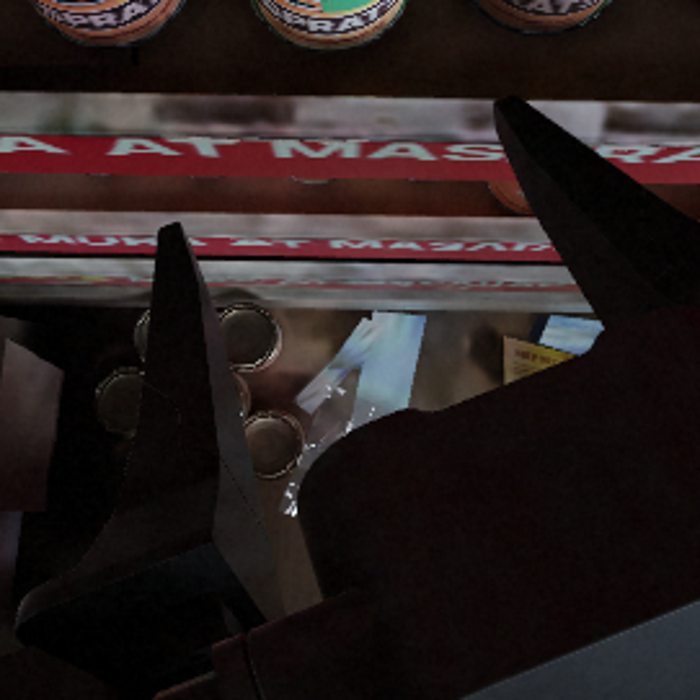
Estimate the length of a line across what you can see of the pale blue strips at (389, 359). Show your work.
Actual size: about 9.4 cm
Opposite edges: (380, 405), (400, 312)
Apparent size = sqrt((400 - 380)^2 + (405 - 312)^2) = 95 px
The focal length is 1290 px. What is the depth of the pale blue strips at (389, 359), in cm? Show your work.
Distance = focal length * actual size / apparent size = 1290 * 9.4 / 95 = 127.6 cm
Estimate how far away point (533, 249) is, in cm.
65.9
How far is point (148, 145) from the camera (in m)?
0.377
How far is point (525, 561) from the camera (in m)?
0.105
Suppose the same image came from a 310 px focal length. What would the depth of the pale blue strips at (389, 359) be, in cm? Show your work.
Distance = focal length * actual size / apparent size = 310 * 9.4 / 95 = 30.7 cm
